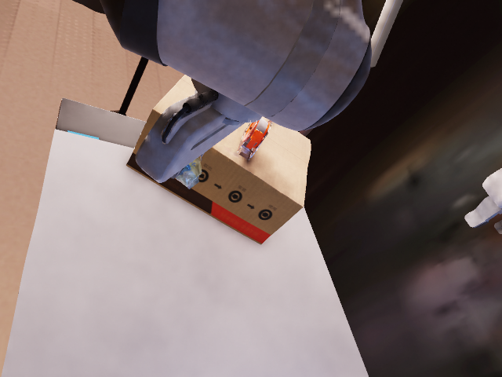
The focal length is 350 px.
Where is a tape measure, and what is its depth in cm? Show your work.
Pixel: (253, 137)
Opposite edges: (240, 155), (264, 120)
Apparent span = √((264 - 240)² + (155 - 120)²) = 42 px
Physical span ≈ 7.0 cm
Depth = focal length × physical span / apparent span = 350 × 7.0 / 42 = 58.3 cm
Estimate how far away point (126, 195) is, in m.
0.551
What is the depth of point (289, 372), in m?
0.514
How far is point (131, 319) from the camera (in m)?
0.438
